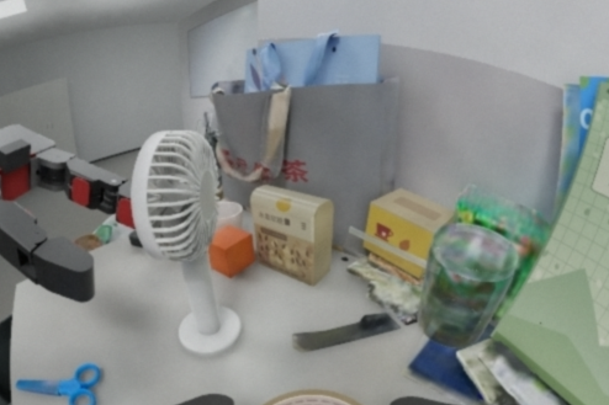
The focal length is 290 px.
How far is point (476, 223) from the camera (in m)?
0.32
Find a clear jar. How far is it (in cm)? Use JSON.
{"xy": [474, 257], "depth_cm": 23.3}
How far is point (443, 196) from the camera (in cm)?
41.1
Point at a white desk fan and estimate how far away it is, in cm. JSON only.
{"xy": [185, 217], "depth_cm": 21.0}
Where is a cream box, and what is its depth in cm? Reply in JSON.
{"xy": [307, 255], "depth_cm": 35.5}
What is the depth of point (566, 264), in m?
0.20
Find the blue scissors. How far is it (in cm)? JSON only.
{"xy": [73, 384], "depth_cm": 19.6}
